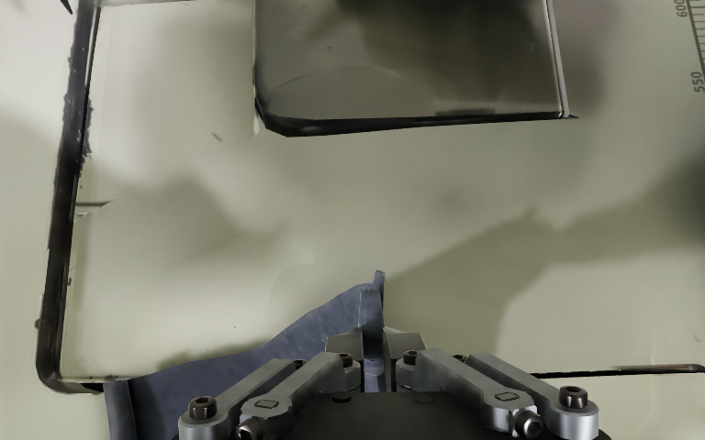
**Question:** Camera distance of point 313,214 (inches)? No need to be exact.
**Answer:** Roughly 12 inches from the viewpoint.

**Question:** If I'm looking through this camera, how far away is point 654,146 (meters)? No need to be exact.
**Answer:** I'd say 0.31 meters.

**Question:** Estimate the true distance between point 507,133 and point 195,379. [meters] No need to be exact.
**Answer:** The distance is about 0.21 meters.

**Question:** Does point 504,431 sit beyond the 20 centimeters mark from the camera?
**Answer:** nope

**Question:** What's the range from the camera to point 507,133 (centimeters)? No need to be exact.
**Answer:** I'd say 31 centimeters.

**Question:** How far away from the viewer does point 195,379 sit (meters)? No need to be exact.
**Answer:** Looks like 0.27 meters.

